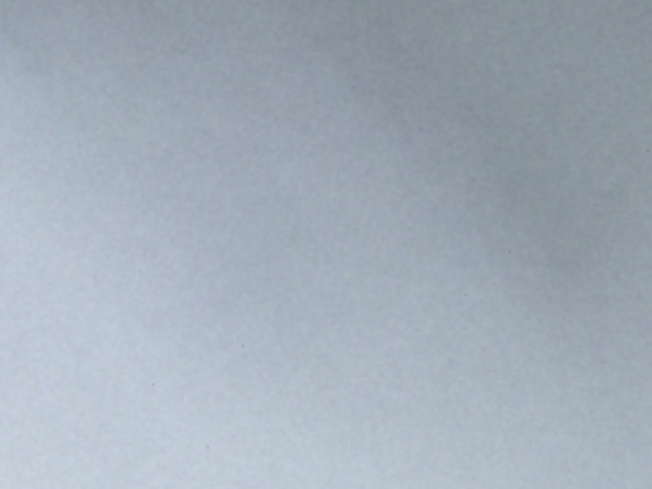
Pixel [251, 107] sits 34.9 cm from the camera.
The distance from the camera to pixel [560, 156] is 34.5 cm.
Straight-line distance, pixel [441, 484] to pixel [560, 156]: 7.4 cm.
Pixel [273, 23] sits 34.1 cm from the camera.
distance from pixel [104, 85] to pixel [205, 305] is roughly 4.7 cm
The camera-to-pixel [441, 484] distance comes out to 38.0 cm.
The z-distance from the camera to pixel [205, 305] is 36.9 cm.
